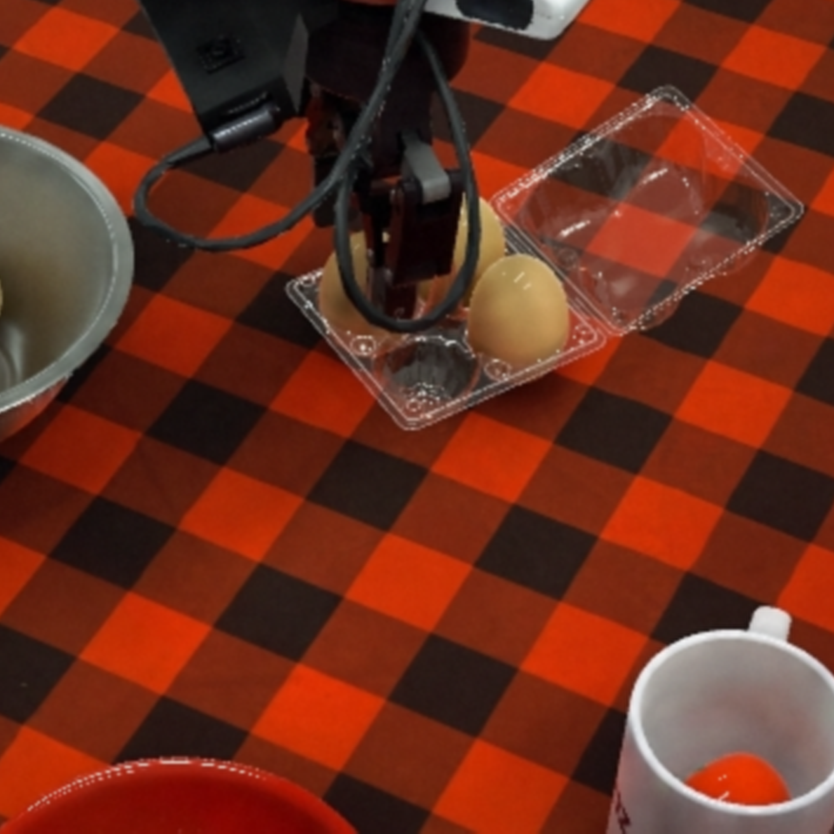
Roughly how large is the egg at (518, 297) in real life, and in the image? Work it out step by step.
Physical size ≈ 4.8 cm
Edges: (518, 254), (518, 363)
Size in pixels = 363 - 254 = 109 px
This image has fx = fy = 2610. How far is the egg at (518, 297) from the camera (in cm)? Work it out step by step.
Depth = focal length × physical size / size in pixels = 2610 × 4.8 / 109 = 114.9 cm
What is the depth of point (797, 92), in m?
1.331
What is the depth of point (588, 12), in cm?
137.6
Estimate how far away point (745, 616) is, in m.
1.093
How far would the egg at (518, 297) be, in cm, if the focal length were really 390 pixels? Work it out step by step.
Depth = focal length × physical size / size in pixels = 390 × 4.8 / 109 = 17.2 cm
